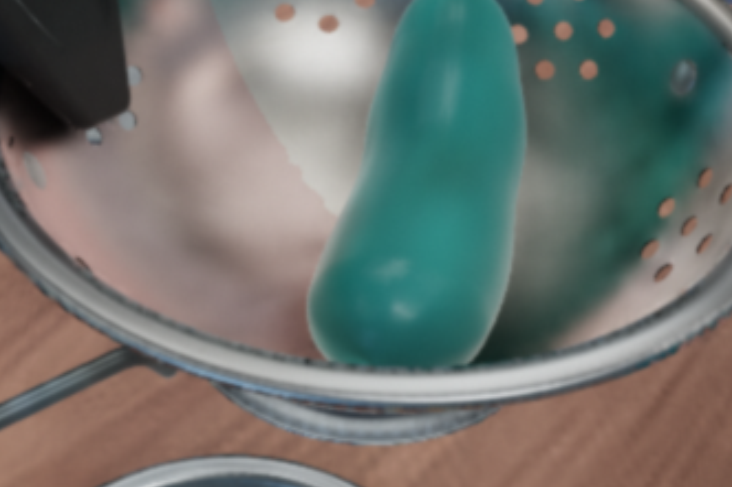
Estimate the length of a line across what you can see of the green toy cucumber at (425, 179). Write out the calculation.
True size: about 2.1 cm
Endpoints: (362, 158), (515, 210)
Size in the image = sqrt((515 - 362)^2 + (210 - 158)^2) = 162 px
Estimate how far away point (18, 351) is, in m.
0.227
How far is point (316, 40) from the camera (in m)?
0.159
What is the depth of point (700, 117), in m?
0.132
